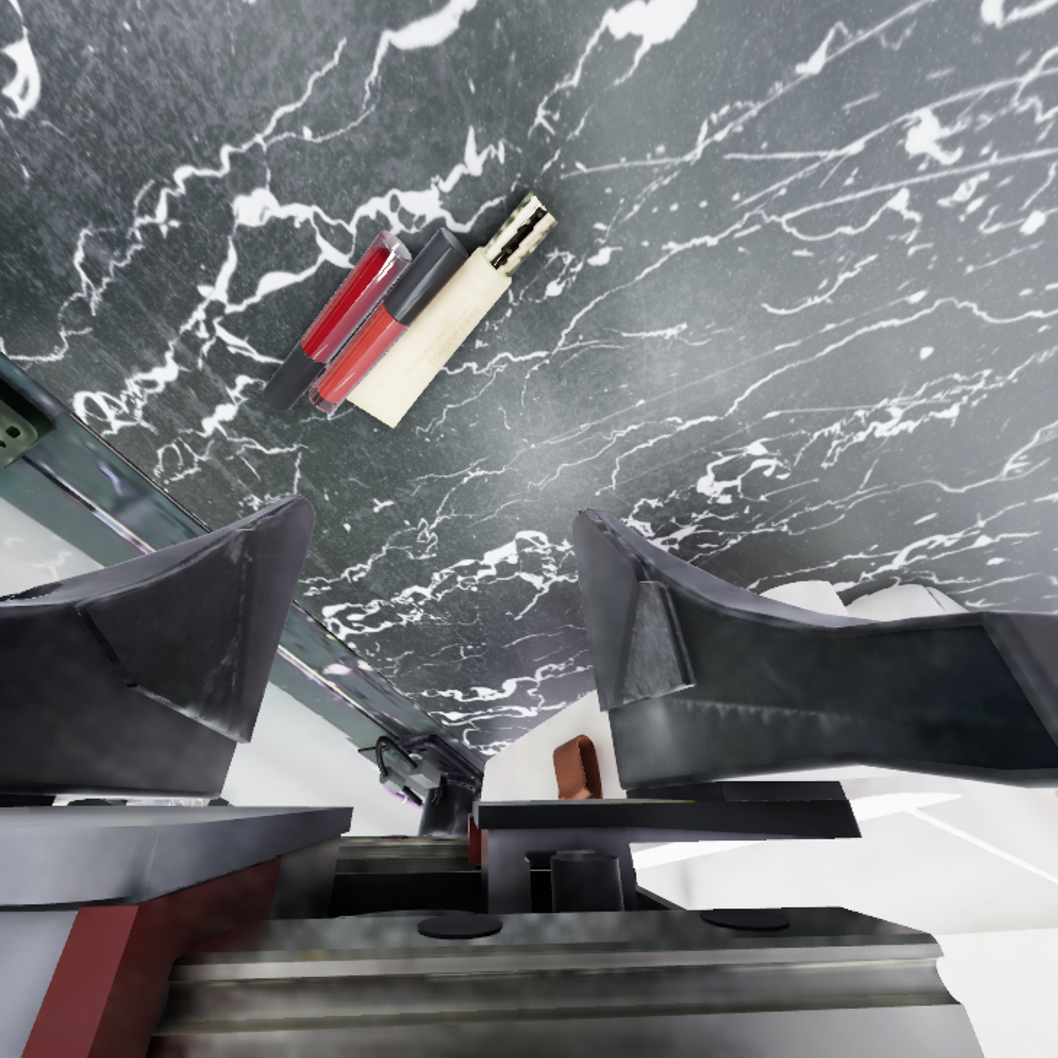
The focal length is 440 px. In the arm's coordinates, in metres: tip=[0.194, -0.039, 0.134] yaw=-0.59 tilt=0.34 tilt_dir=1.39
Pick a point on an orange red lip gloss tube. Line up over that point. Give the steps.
Orange red lip gloss tube: at (360, 363)
Spot straight below the gripper: (491, 372)
Gap right in the image ≈ -0.060 m
Gap up in the image ≈ 0.004 m
Image right, in the arm's axes = (cos(yaw), sin(yaw)) = (cos(-0.59), sin(-0.59)) = (0.831, -0.556)
Image up, in the arm's axes = (-sin(yaw), cos(yaw)) = (0.556, 0.831)
Move = gap right × image right + gap up × image up = -0.060 × (0.831, -0.556) + 0.004 × (0.556, 0.831) = (-0.048, 0.037) m
Goal = tip + move = (0.194, -0.039) + (-0.048, 0.037) = (0.146, -0.002) m
Distance to move = √((-0.048)² + 0.037²) = 0.061 m
Lined up before the move (within 0.02 m)? 0.061 ≥ 0.02, so no
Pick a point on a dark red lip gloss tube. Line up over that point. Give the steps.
Dark red lip gloss tube: at (371, 268)
Spot straight below the gripper: (491, 372)
Gap right in the image ≈ -0.050 m
Gap up in the image ≈ 0.045 m
Image right, in the arm's axes = (cos(yaw), sin(yaw)) = (cos(-0.59), sin(-0.59)) = (0.831, -0.556)
Image up, in the arm's axes = (-sin(yaw), cos(yaw)) = (0.556, 0.831)
Move = gap right × image right + gap up × image up = -0.050 × (0.831, -0.556) + 0.045 × (0.556, 0.831) = (-0.017, 0.065) m
Goal = tip + move = (0.194, -0.039) + (-0.017, 0.065) = (0.177, 0.026) m
Distance to move = √((-0.017)² + 0.065²) = 0.067 m
Lined up before the move (within 0.02 m)? 0.067 ≥ 0.02, so no
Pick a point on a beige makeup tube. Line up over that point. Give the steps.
Beige makeup tube: at (390, 387)
Spot straight below the gripper: (491, 372)
Gap right in the image ≈ -0.049 m
Gap up in the image ≈ -0.009 m
Image right, in the arm's axes = (cos(yaw), sin(yaw)) = (cos(-0.59), sin(-0.59)) = (0.831, -0.556)
Image up, in the arm's axes = (-sin(yaw), cos(yaw)) = (0.556, 0.831)
Move = gap right × image right + gap up × image up = -0.049 × (0.831, -0.556) + (-0.009) × (0.556, 0.831) = (-0.046, 0.020) m
Goal = tip + move = (0.194, -0.039) + (-0.046, 0.020) = (0.148, -0.019) m
Distance to move = √((-0.046)² + 0.020²) = 0.050 m
Lined up before the move (within 0.02 m)? 0.050 ≥ 0.02, so no
